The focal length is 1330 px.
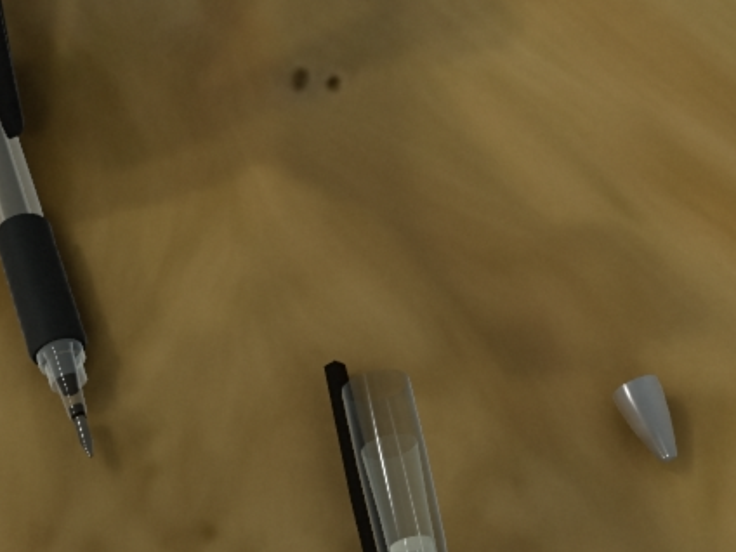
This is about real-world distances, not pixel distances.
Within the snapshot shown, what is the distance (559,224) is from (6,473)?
11.5 cm

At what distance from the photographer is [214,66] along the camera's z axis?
29.2 centimetres

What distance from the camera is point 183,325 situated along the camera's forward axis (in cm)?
25.8

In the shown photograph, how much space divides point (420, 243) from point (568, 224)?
0.098ft

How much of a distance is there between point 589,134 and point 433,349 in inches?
2.41

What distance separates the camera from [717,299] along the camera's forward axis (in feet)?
0.837

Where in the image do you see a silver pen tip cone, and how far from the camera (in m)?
[644,415], 0.234 m

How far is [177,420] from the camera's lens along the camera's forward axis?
9.71 inches

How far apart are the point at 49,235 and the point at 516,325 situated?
0.092 meters

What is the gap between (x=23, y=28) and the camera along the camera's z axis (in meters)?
0.301

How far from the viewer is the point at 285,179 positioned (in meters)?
0.275

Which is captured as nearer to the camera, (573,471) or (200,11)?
(573,471)

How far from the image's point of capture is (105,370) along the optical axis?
0.253 meters

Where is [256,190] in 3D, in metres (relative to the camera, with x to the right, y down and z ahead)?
(-0.023, -0.018, 0.274)

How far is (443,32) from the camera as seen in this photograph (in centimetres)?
29.5

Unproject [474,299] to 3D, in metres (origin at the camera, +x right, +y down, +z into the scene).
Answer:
(0.021, 0.004, 0.258)
